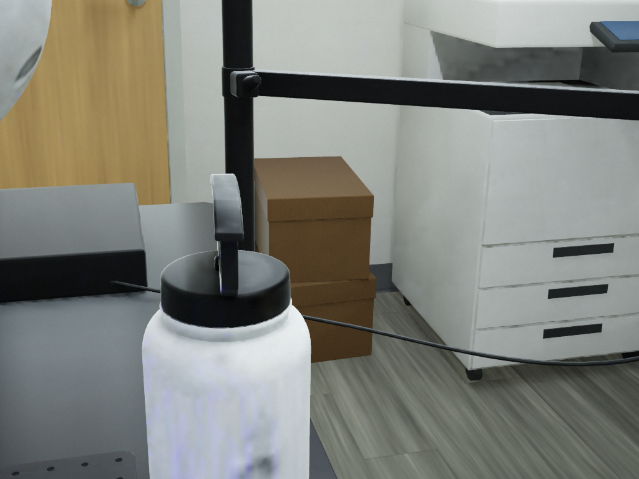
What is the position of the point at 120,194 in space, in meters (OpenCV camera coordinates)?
(-0.284, -0.064, 1.172)

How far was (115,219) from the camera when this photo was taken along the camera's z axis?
3.498 feet

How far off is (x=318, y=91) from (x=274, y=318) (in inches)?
15.71

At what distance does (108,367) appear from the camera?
80.8 centimetres

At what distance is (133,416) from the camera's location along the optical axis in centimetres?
72.5

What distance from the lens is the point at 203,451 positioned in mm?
410

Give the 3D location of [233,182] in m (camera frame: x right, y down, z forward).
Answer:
(-0.043, -0.029, 0.412)

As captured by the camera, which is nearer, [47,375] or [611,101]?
[611,101]

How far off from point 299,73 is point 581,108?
0.255 m

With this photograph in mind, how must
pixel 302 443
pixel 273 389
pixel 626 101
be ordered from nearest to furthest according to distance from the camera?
pixel 273 389, pixel 302 443, pixel 626 101

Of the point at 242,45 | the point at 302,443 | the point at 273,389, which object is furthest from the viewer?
the point at 242,45

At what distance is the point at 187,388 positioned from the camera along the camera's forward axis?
1.313ft

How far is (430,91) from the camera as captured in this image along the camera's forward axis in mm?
740

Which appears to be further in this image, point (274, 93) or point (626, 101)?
point (274, 93)

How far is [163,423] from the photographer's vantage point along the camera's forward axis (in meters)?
0.416

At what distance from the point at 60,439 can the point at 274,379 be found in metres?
0.358

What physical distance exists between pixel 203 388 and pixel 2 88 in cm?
20.3

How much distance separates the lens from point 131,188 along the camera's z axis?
3.945ft

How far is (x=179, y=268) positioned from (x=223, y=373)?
63 mm

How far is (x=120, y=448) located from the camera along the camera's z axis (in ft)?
2.227

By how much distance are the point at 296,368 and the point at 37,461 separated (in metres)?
0.322

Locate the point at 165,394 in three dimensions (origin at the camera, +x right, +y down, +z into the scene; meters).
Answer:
(-0.077, 0.077, 0.409)
